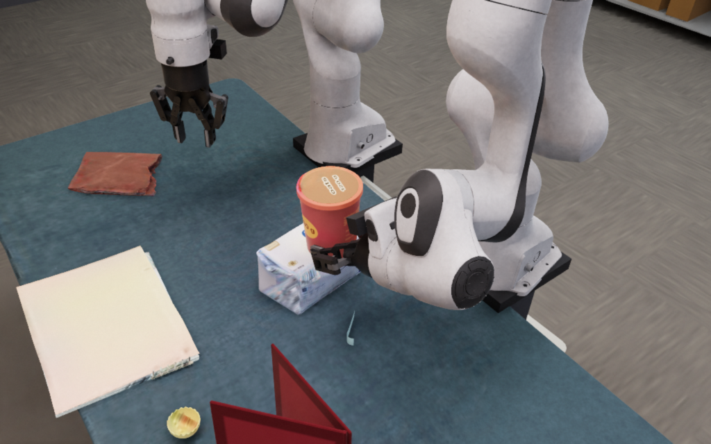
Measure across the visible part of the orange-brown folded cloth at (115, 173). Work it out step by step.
True size ≈ 16.9 cm
Opposite edges: (76, 172), (151, 174)
Size in the image = √((151 - 76)² + (174 - 172)²) = 75 px
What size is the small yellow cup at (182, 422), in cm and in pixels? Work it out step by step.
True size ≈ 4.8 cm
Opposite edges: (171, 434), (195, 410)
Size in the image = √((195 - 171)² + (434 - 410)²) = 34 px
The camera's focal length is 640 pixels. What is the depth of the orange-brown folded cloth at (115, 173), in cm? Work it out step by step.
Distance = focal length · true size / size in the image = 640 · 16.9 / 75 = 144.2 cm
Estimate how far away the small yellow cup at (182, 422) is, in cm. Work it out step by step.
Distance = focal length · true size / size in the image = 640 · 4.8 / 34 = 90.4 cm
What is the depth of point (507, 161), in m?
0.840
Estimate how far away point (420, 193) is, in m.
0.795
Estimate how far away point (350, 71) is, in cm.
135.2
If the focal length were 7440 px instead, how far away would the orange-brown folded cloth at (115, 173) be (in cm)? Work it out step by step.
Distance = focal length · true size / size in the image = 7440 · 16.9 / 75 = 1676.5 cm
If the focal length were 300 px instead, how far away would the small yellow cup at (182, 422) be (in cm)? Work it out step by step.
Distance = focal length · true size / size in the image = 300 · 4.8 / 34 = 42.4 cm
